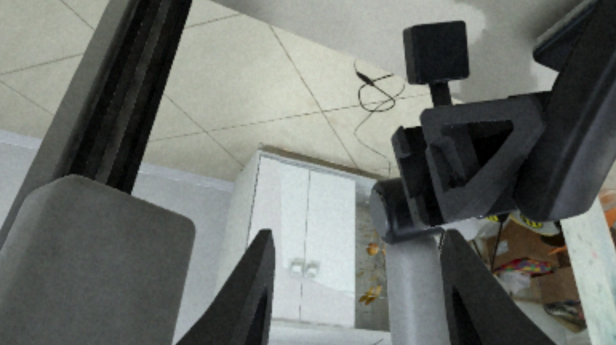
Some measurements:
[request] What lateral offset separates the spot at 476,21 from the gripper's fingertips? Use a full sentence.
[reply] Lining my fingers up with the spot at 476,21 takes a sideways move of 0.121 m to the right.
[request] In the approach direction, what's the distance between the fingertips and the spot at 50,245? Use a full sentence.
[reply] Projected onto the approach axis, the distance from the fingertips to the spot at 50,245 comes to 0.147 m.
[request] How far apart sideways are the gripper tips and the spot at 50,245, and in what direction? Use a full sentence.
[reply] For the fingers to line up with the spot at 50,245, the hand should shift 0.268 m to the left.
